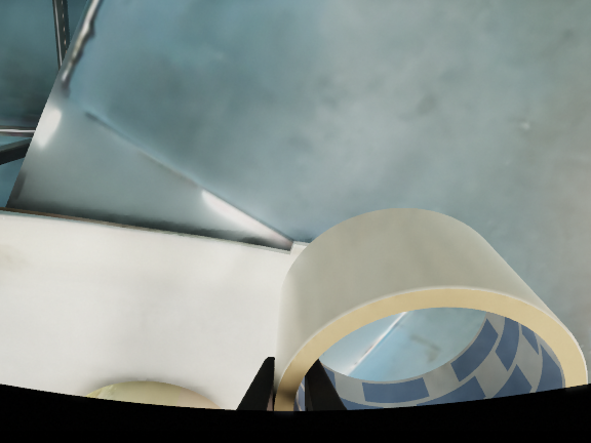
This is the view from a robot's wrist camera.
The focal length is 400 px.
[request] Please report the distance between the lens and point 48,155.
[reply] around 22.9 cm
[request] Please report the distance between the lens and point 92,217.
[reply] around 24.5 cm
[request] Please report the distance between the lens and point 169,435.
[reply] around 1.9 cm
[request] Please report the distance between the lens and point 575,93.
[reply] around 21.8 cm
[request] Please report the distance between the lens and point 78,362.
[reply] around 26.8 cm
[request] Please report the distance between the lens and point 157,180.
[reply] around 23.6 cm
